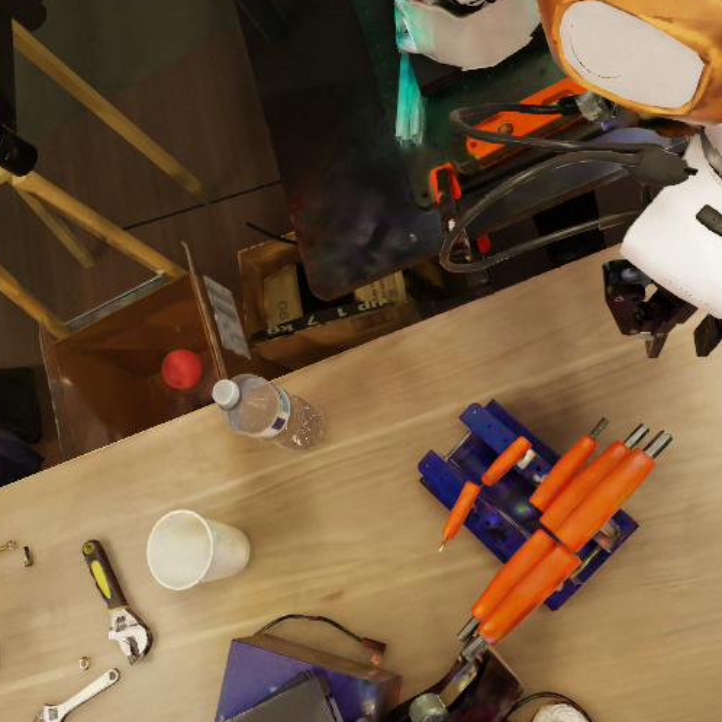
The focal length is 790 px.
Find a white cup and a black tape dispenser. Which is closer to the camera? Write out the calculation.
White cup: at (194, 555), depth ≈ 96.6 cm
Black tape dispenser: at (483, 705), depth ≈ 77.1 cm
Compare the depths: 77.1 < 96.6
Closer to the camera: black tape dispenser
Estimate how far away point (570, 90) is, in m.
0.772
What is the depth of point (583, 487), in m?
0.612
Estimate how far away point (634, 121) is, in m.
0.463
